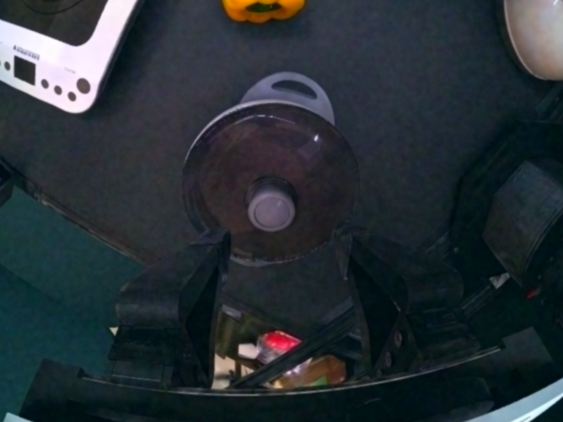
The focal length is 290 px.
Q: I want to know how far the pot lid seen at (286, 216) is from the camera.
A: About 6.6 inches.
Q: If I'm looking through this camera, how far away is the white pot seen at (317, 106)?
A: Approximately 6.7 inches.
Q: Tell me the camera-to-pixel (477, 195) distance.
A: It's roughly 9.5 inches from the lens.
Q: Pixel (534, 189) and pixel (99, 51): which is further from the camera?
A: Pixel (534, 189) is the more distant one.
